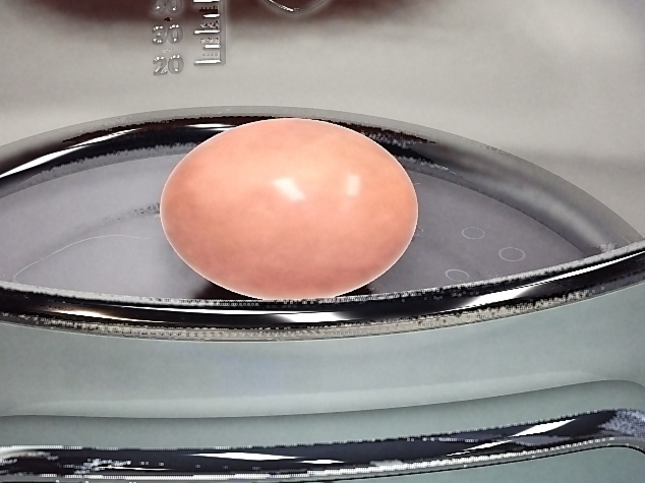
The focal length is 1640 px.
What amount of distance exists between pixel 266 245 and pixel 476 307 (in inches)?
5.36

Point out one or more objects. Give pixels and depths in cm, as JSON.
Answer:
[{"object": "brown egg", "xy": [230, 204], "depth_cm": 35.4}]

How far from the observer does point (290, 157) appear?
355 mm

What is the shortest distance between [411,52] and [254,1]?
4.3cm

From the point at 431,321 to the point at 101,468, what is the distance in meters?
0.048

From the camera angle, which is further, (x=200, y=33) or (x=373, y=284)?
(x=200, y=33)

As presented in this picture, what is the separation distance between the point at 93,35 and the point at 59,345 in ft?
0.699

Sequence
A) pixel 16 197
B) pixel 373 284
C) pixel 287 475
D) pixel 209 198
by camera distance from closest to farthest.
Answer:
pixel 287 475
pixel 209 198
pixel 373 284
pixel 16 197

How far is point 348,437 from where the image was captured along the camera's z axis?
0.724 ft

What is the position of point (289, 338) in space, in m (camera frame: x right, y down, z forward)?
(-0.004, 0.013, 0.218)

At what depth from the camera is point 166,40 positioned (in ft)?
1.407

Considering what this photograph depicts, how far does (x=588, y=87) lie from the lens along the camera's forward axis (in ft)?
1.296

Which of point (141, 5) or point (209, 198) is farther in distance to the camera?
point (141, 5)

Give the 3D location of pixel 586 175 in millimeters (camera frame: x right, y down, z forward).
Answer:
(65, -16, 404)

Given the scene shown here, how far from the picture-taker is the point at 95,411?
22.5cm

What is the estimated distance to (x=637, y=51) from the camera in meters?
0.376

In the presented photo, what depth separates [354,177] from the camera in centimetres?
35.6

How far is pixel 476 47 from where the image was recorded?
416 mm
